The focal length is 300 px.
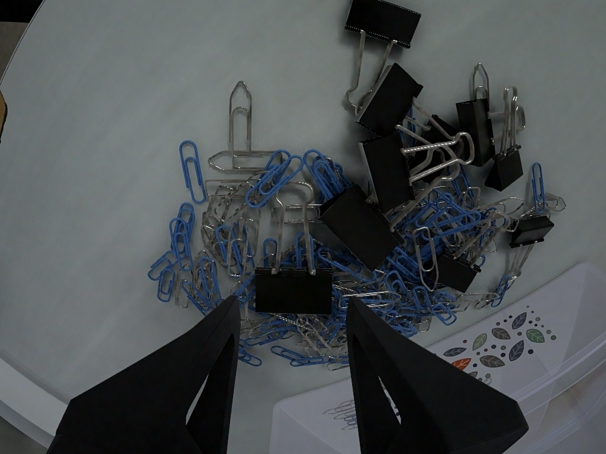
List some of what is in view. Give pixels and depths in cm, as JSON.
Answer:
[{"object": "black binder clip", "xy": [274, 295], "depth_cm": 12.6}]

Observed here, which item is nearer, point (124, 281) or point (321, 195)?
point (321, 195)

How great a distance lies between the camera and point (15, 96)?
93mm

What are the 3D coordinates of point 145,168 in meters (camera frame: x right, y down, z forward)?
(-0.068, -0.025, 0.118)

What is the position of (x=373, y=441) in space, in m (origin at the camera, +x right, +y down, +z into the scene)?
(0.022, 0.068, 0.078)

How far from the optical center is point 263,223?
132 millimetres

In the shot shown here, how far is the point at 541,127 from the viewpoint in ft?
0.372

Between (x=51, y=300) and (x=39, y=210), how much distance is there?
0.071 m

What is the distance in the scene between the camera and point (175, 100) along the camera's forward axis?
0.106 meters

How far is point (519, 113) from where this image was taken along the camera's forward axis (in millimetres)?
111

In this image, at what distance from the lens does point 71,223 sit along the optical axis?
0.127 meters

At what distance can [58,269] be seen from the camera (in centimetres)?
14.1

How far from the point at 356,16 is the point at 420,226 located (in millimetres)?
87

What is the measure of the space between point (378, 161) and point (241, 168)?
54mm

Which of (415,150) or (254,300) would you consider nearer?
(415,150)

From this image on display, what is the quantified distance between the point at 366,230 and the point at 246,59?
3.15 inches

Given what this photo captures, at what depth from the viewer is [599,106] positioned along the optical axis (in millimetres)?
105
